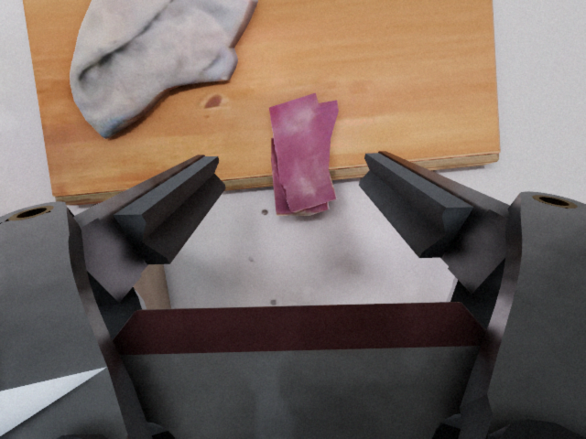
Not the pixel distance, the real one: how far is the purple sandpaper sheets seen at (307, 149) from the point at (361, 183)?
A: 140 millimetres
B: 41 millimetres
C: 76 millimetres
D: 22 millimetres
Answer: C
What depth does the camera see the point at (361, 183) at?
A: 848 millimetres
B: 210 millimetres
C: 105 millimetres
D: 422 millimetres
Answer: C
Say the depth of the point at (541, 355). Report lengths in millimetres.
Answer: 15 millimetres.
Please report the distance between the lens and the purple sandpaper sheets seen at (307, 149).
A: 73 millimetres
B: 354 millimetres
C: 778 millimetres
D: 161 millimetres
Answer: D
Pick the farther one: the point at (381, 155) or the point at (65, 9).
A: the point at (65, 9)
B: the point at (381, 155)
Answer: A
